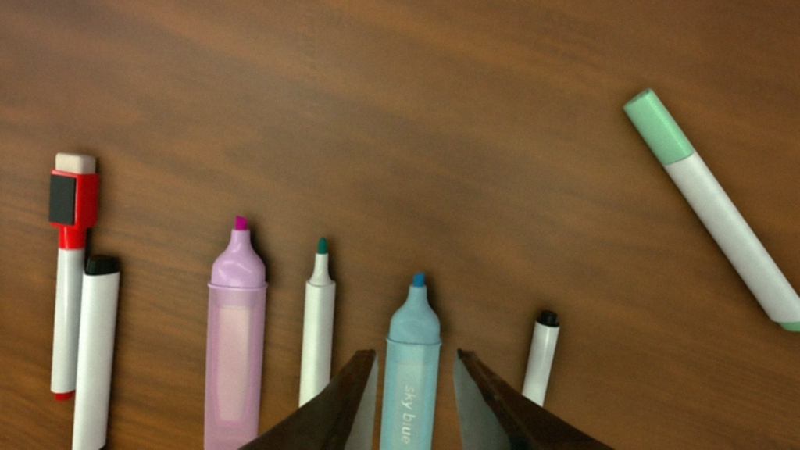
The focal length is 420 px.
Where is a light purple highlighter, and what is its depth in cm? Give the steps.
Position in the image: (229, 390)
Edge pixels: (207, 332), (263, 333)
Size in the image = √((263 − 207)² + (333 − 332)²) = 56 px
Physical size ≈ 2.3 cm
Depth = focal length × physical size / size in the image = 420 × 2.3 / 56 = 17.2 cm
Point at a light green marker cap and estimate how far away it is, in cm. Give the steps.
Position in the image: (666, 132)
Edge pixels: (635, 96), (679, 159)
Size in the image = √((679 − 635)² + (159 − 96)²) = 77 px
Physical size ≈ 3.1 cm
Depth = focal length × physical size / size in the image = 420 × 3.1 / 77 = 16.9 cm
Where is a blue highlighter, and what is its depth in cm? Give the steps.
Position in the image: (406, 361)
Edge pixels: (386, 360), (438, 363)
Size in the image = √((438 − 386)² + (363 − 360)²) = 52 px
Physical size ≈ 2.3 cm
Depth = focal length × physical size / size in the image = 420 × 2.3 / 52 = 18.6 cm
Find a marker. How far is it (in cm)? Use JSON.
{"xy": [716, 201], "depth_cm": 16.9}
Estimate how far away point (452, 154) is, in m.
0.180
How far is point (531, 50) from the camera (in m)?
0.174
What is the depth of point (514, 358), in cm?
19.2
